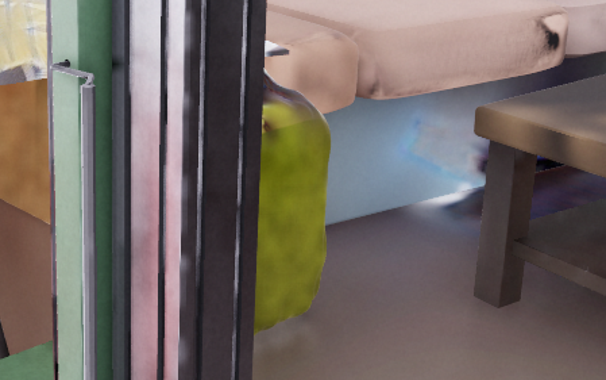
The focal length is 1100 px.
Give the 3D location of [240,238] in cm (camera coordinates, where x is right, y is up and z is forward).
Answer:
(-4.7, -3.7, 83.9)

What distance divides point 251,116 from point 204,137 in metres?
0.044

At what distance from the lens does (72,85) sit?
78.5 centimetres

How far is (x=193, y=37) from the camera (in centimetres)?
74.1

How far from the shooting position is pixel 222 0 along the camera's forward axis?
752 mm

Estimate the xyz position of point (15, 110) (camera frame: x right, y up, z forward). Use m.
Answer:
(-0.409, 0.113, 1.536)

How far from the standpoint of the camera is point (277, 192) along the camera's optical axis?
1805mm

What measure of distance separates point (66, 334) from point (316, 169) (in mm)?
1036

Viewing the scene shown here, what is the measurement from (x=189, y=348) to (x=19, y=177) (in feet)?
2.694

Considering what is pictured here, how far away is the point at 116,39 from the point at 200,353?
0.802 ft

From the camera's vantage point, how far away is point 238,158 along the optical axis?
2.649 feet

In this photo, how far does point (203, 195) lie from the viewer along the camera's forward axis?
795 millimetres

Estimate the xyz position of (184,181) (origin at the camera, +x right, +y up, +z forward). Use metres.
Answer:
(-0.083, 0.006, 0.773)

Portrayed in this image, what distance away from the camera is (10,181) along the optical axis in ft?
5.209

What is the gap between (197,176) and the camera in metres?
0.781

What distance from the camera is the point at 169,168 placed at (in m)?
0.776

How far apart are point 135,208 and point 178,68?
12.6cm

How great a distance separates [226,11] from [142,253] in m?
0.194
